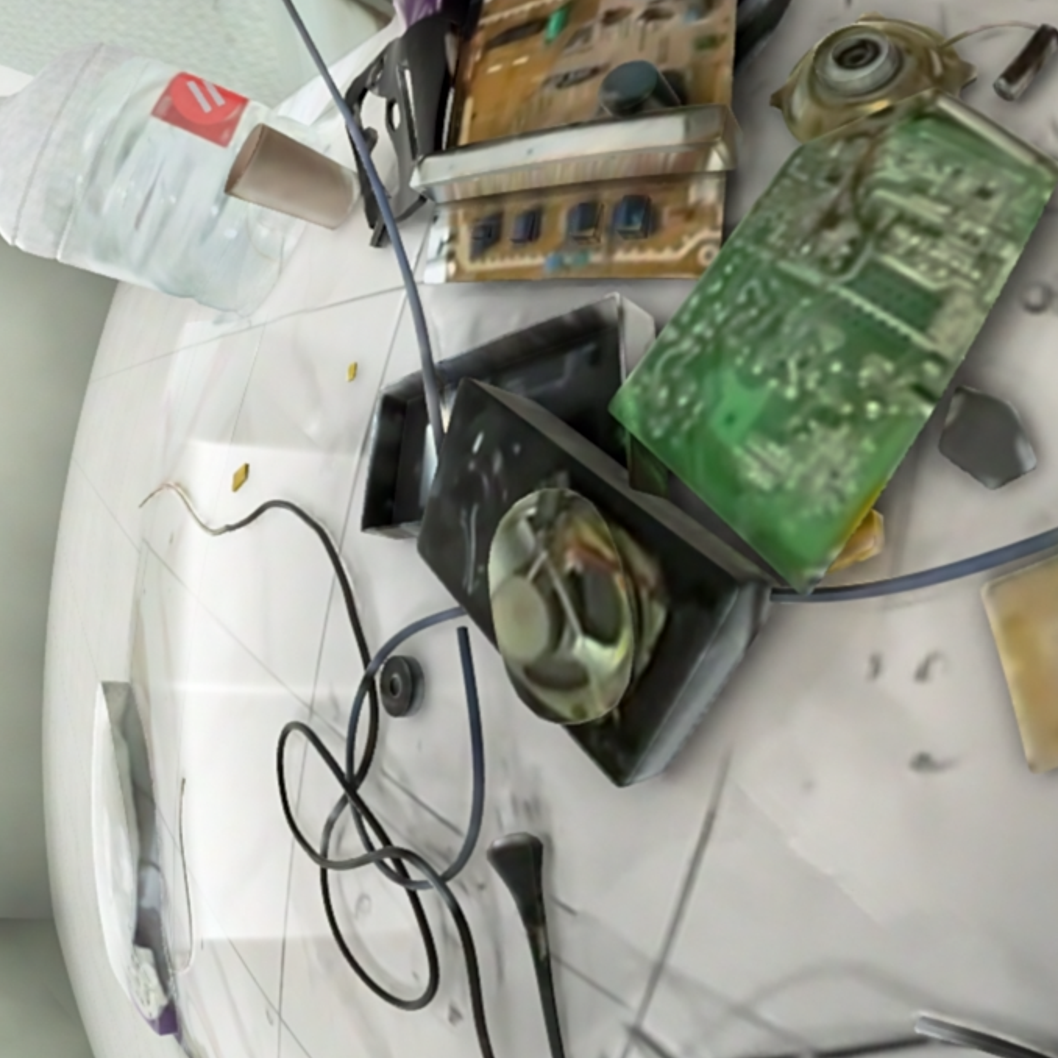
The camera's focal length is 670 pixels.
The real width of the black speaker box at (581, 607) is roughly 8.0cm.
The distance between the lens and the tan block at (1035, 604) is 17.1cm.
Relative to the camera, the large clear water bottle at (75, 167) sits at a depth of 47.0cm.
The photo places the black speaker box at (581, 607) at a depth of 22.5cm.
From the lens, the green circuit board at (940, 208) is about 19.7cm away.
